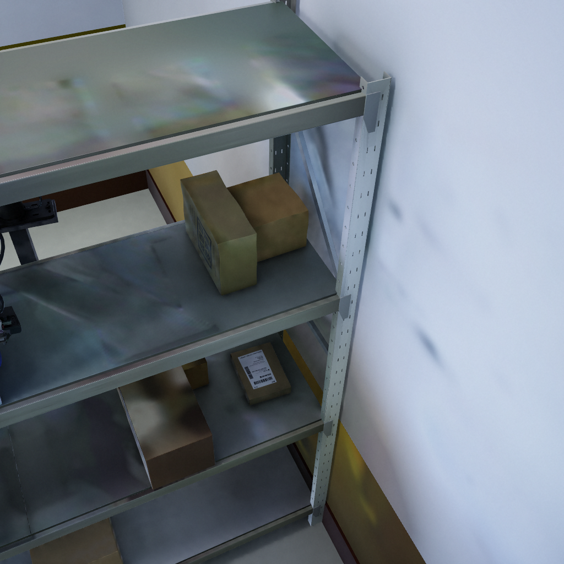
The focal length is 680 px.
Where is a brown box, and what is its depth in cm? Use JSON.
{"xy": [172, 437], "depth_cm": 174.7}
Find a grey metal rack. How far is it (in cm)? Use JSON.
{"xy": [270, 55], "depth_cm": 127.0}
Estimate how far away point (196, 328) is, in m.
1.500
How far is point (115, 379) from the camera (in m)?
1.426
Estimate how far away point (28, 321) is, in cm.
150.2
